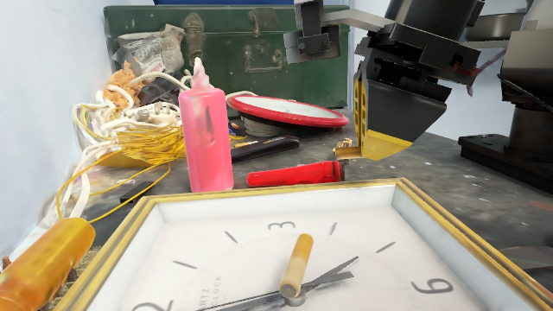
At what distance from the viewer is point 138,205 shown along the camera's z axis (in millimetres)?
268

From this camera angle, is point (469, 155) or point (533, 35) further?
point (469, 155)

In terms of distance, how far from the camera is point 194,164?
360 millimetres

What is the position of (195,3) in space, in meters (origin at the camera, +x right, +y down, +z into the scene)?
(-0.215, -0.406, 0.821)

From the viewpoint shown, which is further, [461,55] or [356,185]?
[356,185]

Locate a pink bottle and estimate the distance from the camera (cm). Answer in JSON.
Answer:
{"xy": [199, 120], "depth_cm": 34.2}

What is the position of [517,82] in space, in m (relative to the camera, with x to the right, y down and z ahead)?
(0.271, -0.082, 0.348)

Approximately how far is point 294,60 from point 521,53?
27.8cm

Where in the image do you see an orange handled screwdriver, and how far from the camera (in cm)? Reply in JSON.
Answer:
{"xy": [72, 238], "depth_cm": 21.8}

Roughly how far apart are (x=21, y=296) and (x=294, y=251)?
0.152m

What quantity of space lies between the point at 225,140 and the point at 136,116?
24.0 centimetres

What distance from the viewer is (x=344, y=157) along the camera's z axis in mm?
268

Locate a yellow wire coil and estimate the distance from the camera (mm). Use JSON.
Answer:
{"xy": [143, 153], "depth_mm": 474}

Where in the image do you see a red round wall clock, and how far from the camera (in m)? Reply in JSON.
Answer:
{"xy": [291, 109], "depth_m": 0.664}

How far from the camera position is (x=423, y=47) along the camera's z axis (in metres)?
0.192

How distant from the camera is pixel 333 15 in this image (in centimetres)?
21.5

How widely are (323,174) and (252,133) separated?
0.309 metres

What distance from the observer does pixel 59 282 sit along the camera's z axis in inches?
7.64

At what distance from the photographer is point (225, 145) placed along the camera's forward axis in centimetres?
36.7

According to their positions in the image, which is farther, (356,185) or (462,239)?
(356,185)

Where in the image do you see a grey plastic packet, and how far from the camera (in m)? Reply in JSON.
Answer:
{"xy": [164, 53], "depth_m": 0.670}

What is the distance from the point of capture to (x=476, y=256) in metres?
0.183
